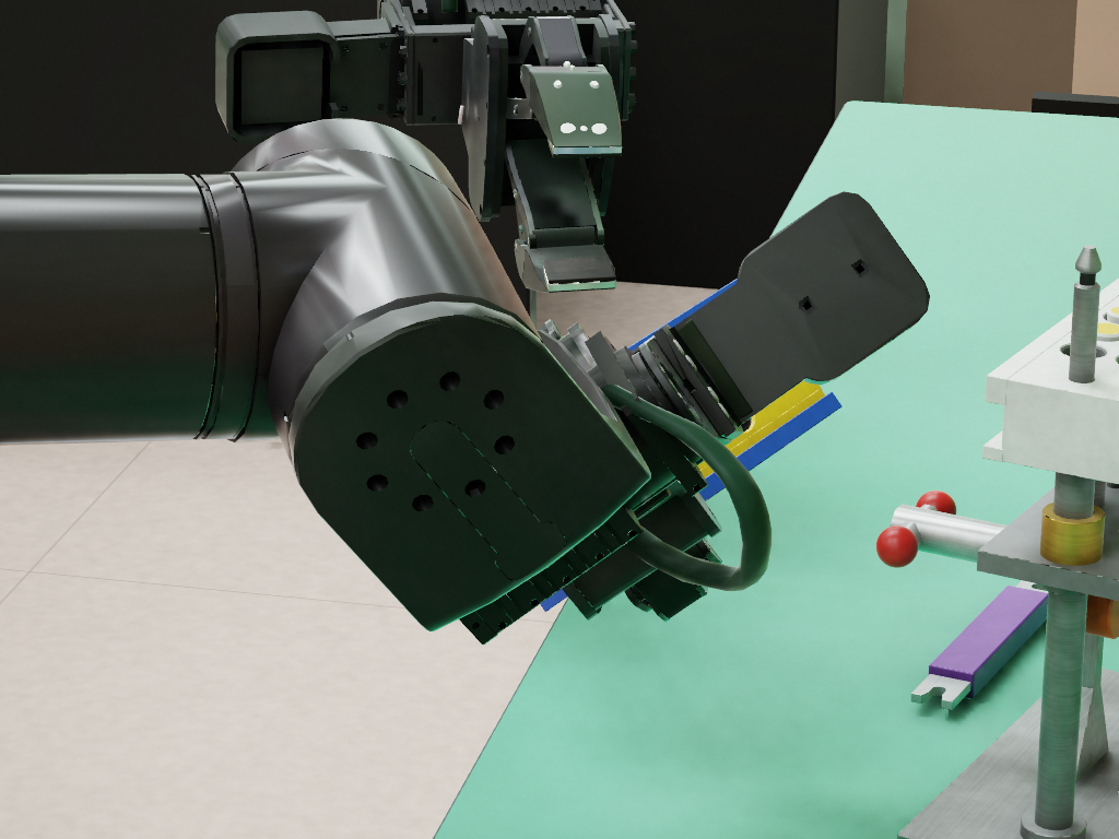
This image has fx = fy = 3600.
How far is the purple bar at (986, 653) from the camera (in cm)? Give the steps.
Physical size ≈ 2.3 cm
Edges: (963, 630), (1000, 667)
Size in the image = √((1000 - 963)² + (667 - 630)²) = 52 px
Distance = focal length × physical size / size in the image = 3600 × 2.3 / 52 = 159.2 cm
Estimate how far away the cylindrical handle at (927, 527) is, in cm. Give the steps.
Physical size ≈ 4.4 cm
Edges: (883, 531), (998, 523)
Size in the image = √((998 - 883)² + (531 - 523)²) = 115 px
Distance = focal length × physical size / size in the image = 3600 × 4.4 / 115 = 137.7 cm
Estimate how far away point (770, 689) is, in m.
1.477
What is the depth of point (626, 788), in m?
1.391
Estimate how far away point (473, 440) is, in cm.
97.7
